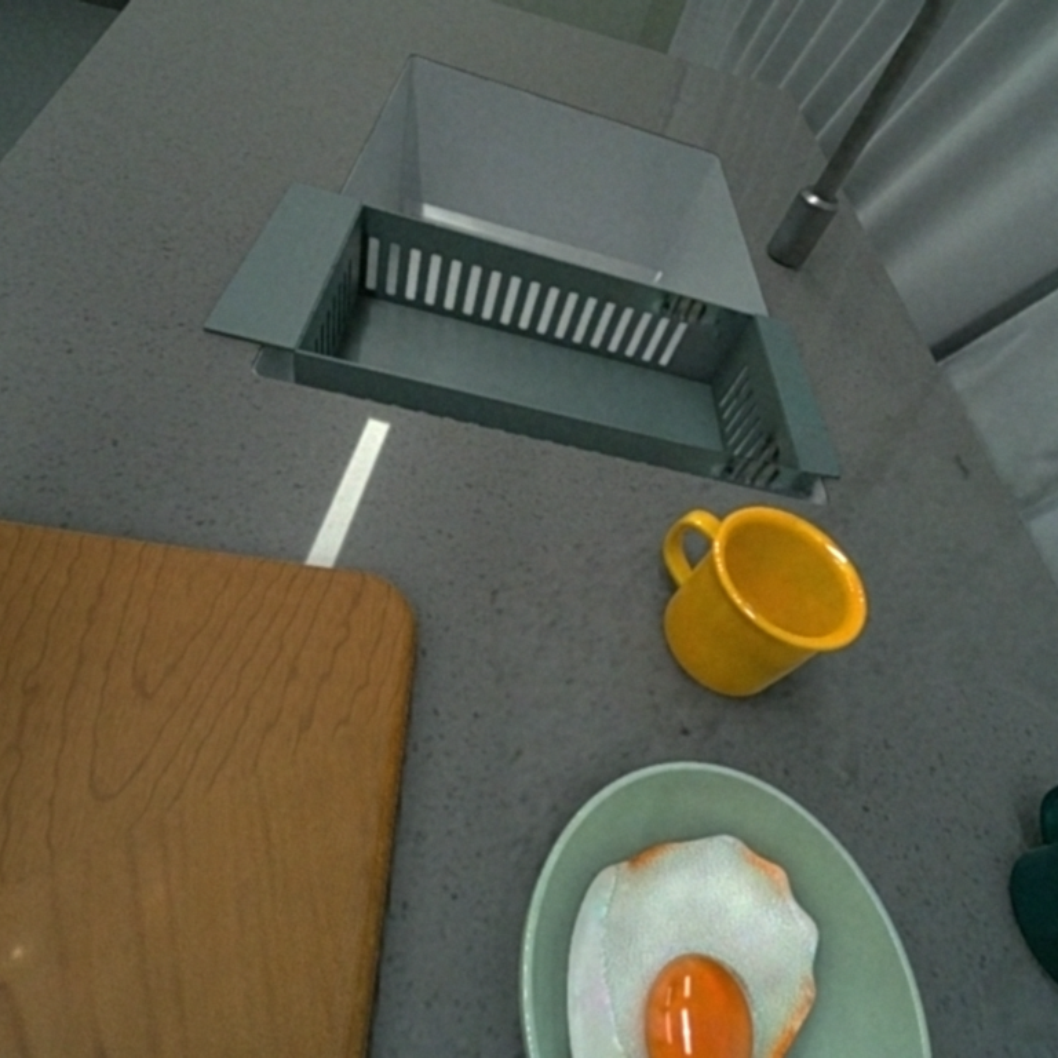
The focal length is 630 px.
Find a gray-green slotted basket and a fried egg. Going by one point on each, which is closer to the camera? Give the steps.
Gray-green slotted basket: pixel (281, 301), depth ≈ 42.2 cm
Fried egg: pixel (671, 953), depth ≈ 23.2 cm
Compare the depths: 23.2 < 42.2
Answer: fried egg
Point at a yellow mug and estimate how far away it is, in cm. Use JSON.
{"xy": [750, 580], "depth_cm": 36.0}
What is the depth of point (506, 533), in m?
0.360
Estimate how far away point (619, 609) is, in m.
0.349
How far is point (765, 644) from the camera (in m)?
0.290
